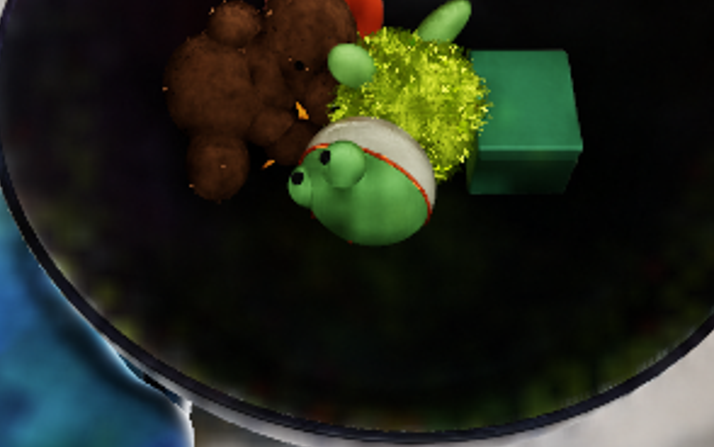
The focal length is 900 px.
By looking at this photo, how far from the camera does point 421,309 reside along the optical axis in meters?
0.228

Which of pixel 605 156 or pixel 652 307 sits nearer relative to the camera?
pixel 652 307

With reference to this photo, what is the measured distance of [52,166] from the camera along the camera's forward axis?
204mm

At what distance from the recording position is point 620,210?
237 millimetres

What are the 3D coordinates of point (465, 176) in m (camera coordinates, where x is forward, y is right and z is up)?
(0.248, 0.030, 0.013)

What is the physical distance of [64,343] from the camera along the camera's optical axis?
0.217 m

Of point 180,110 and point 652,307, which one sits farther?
point 180,110

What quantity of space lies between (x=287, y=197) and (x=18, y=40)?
0.078 metres

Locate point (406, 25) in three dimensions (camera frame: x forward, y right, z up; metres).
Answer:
(0.271, 0.015, 0.060)

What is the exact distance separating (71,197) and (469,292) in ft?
0.323

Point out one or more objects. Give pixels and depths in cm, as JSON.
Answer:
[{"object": "green block", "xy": [542, 91], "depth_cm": 23.2}, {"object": "green plush toy", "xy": [355, 190], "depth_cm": 20.3}, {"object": "brown toy", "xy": [246, 78], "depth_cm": 22.8}]

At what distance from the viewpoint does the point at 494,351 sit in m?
0.223

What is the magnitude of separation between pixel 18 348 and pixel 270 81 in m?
0.086

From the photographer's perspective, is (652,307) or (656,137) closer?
(652,307)

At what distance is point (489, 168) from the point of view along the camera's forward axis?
0.232 metres

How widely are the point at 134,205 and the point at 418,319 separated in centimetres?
7.6

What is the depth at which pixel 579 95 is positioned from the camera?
255 mm

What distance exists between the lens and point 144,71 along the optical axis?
24.2 cm
